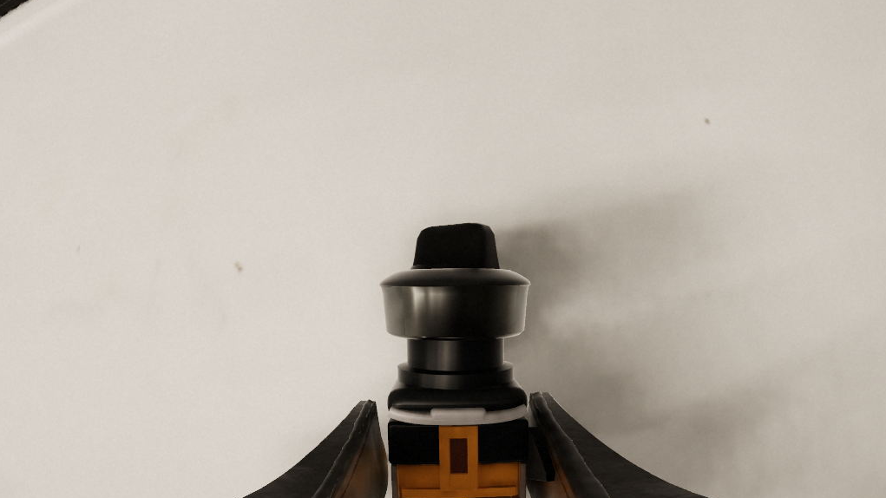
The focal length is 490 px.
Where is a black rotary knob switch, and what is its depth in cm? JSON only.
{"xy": [475, 446], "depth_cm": 8.8}
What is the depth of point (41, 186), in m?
0.152
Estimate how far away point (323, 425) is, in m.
0.142
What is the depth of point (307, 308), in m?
0.149
